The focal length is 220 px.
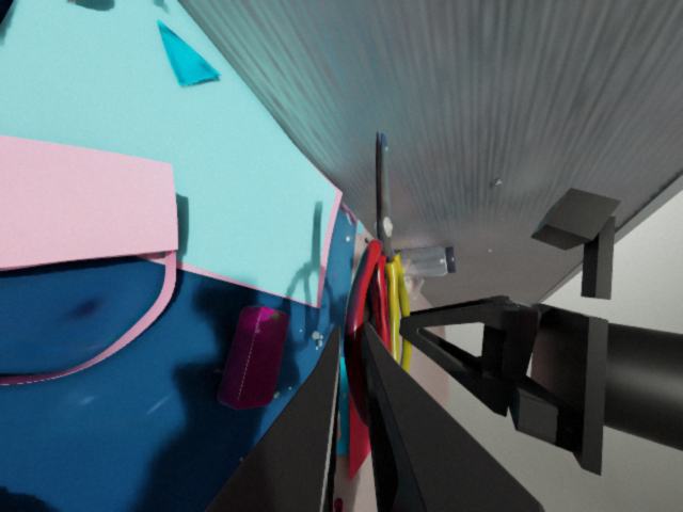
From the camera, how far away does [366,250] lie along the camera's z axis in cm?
13.1

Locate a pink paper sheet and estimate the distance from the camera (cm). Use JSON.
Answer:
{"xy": [330, 228], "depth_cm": 38.1}

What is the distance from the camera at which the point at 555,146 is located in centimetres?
28.6

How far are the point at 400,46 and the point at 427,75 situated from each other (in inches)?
1.56

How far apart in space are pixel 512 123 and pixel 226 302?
0.380 m

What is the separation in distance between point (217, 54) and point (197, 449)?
0.368m

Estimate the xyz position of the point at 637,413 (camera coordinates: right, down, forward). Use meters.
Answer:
(0.140, 0.075, 0.104)

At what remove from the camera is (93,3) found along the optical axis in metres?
0.148

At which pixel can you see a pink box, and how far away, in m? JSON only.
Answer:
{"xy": [124, 207], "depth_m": 0.122}

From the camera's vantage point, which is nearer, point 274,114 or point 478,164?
point 274,114

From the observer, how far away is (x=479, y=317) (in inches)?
5.69

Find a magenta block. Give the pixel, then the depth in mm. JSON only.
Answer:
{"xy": [251, 351], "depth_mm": 199}

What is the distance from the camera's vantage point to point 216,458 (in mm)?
193

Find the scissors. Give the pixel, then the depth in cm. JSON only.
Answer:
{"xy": [383, 304], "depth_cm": 13.6}

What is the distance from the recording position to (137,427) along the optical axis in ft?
0.494

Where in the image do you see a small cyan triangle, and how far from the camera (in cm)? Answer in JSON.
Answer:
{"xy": [179, 49], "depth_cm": 19.1}

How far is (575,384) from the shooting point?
0.106 meters

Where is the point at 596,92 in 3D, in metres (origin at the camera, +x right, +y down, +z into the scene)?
(0.260, -0.167, 0.225)

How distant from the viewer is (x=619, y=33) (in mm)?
184

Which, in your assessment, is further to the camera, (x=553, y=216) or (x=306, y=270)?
(x=306, y=270)

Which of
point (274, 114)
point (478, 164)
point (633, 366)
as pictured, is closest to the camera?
point (633, 366)

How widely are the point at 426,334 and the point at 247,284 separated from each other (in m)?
0.179
